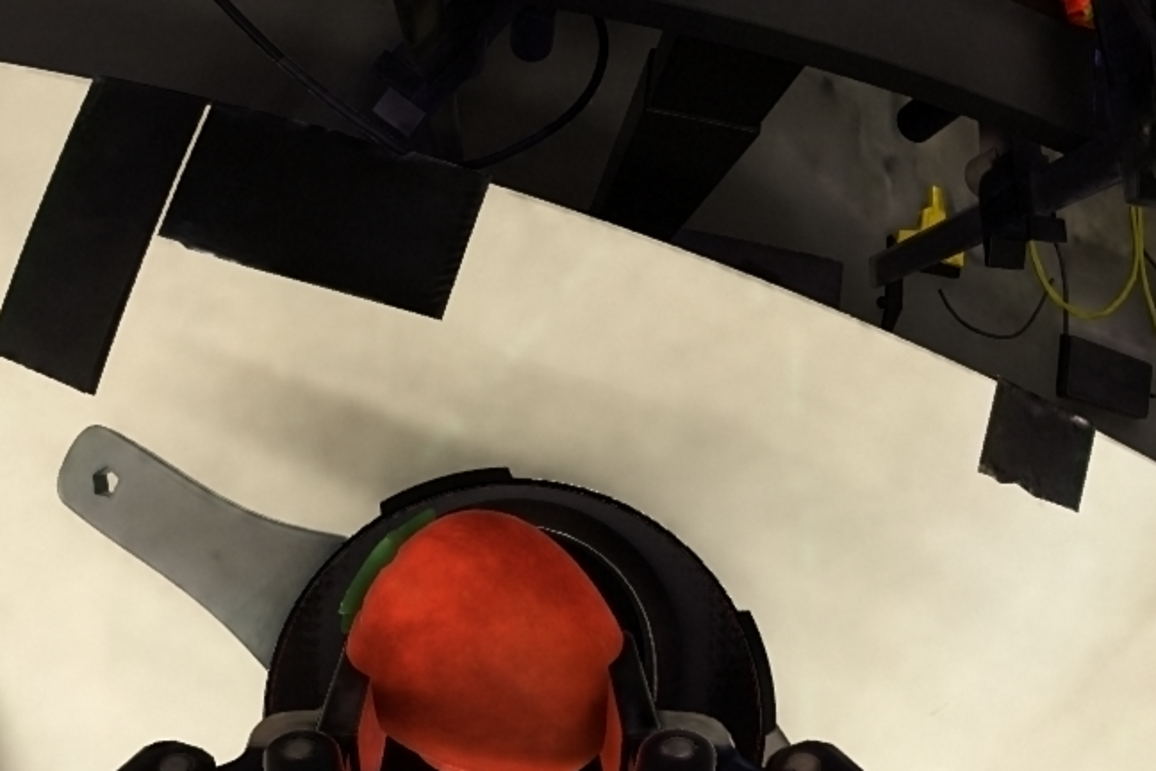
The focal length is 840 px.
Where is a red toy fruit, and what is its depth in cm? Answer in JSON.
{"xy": [475, 696], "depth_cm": 13.7}
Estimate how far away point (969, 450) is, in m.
0.255
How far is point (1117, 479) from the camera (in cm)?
25.4
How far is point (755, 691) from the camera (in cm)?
17.4
